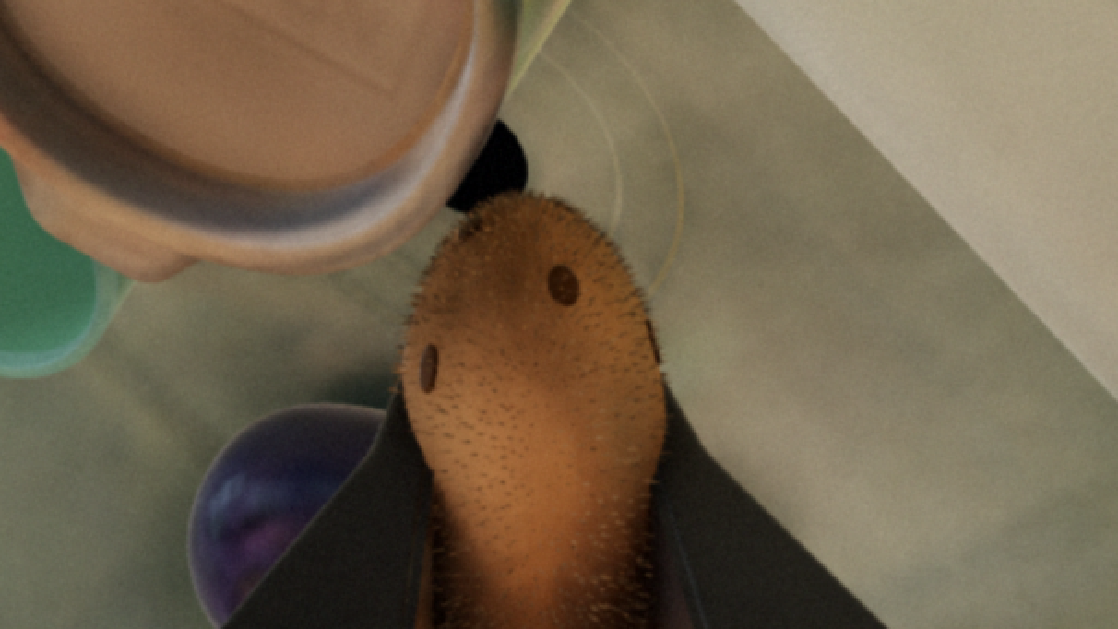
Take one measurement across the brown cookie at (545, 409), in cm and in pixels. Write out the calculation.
True size ~ 2.7 cm
Opposite edges: (407, 409), (665, 409)
Size in the image = 665 - 407 = 258 px
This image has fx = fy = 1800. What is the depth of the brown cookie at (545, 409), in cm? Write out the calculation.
Depth = focal length * true size / size in the image = 1800 * 2.7 / 258 = 18.8 cm
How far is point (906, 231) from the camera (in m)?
0.221
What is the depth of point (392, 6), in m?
0.161
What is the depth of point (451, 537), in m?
0.178
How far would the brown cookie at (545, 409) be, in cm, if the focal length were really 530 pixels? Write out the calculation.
Depth = focal length * true size / size in the image = 530 * 2.7 / 258 = 5.5 cm
